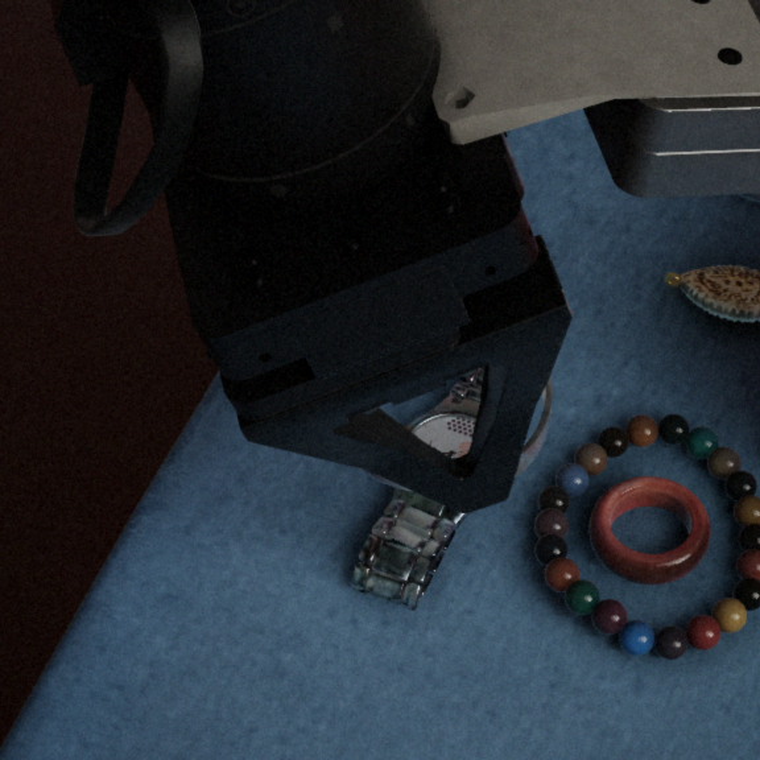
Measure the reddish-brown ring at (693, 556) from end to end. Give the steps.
True size ≈ 2.9 cm
Edge pixels: (588, 531), (709, 531)
Size in pixels = 709 - 588 = 121 px
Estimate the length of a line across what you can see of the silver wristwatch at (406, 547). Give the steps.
True size ≈ 1.9 cm
Edge pixels: (372, 528), (439, 565)
Size in pixels = √((439 - 372)² + (565 - 528)²) = 77 px
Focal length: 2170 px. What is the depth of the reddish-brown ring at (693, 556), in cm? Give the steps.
Depth = focal length · true size / size in pixels = 2170 · 2.9 / 121 = 52.0 cm
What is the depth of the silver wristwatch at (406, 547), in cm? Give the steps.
Depth = focal length · true size / size in pixels = 2170 · 1.9 / 77 = 53.5 cm
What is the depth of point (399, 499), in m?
0.534
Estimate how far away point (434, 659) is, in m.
0.511
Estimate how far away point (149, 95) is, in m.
0.399
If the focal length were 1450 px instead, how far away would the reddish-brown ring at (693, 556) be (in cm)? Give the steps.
Depth = focal length · true size / size in pixels = 1450 · 2.9 / 121 = 34.8 cm
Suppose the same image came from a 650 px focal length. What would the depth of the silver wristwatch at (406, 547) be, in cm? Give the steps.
Depth = focal length · true size / size in pixels = 650 · 1.9 / 77 = 16.0 cm
